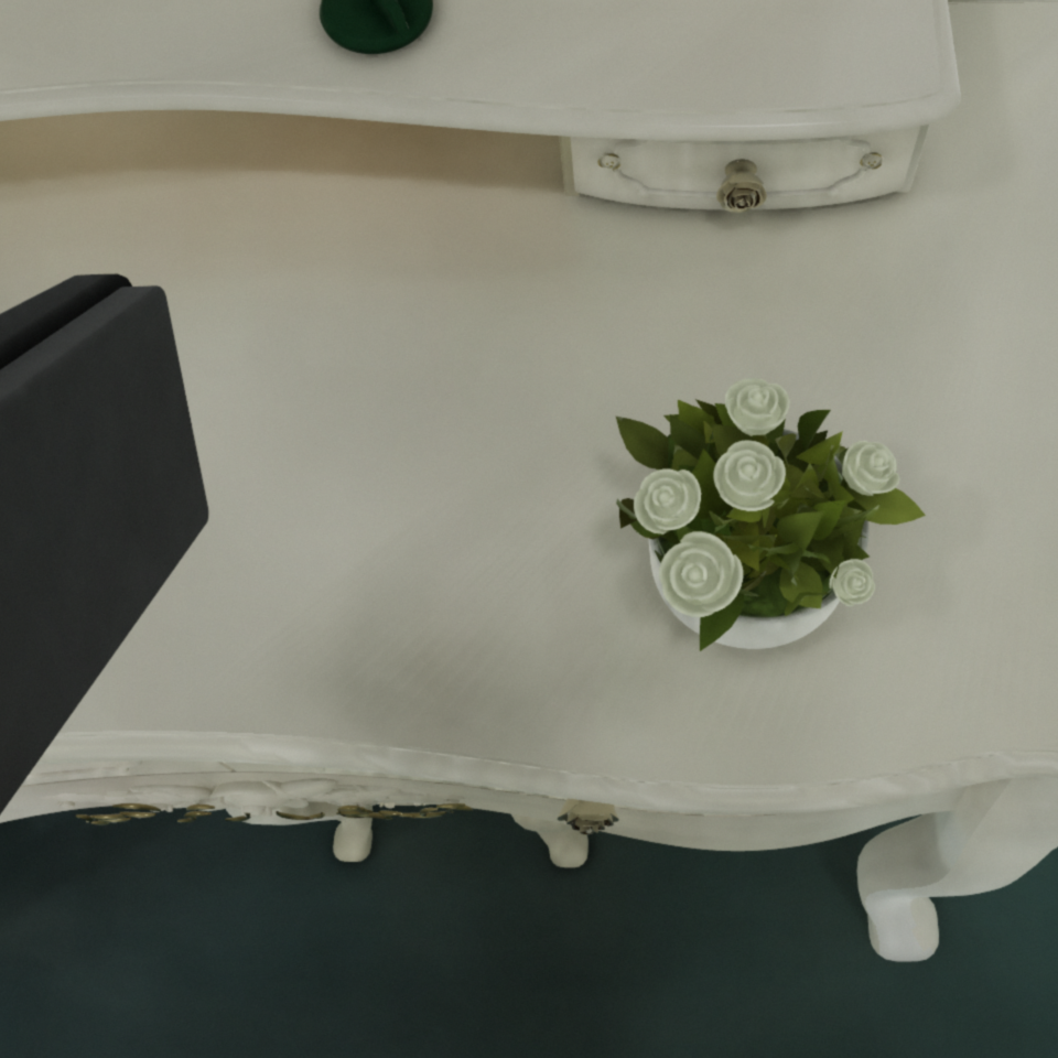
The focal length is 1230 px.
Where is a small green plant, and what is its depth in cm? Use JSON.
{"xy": [751, 530], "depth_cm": 47.9}
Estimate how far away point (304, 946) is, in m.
1.244
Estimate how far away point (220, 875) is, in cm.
127.2
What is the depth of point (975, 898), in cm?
124.9
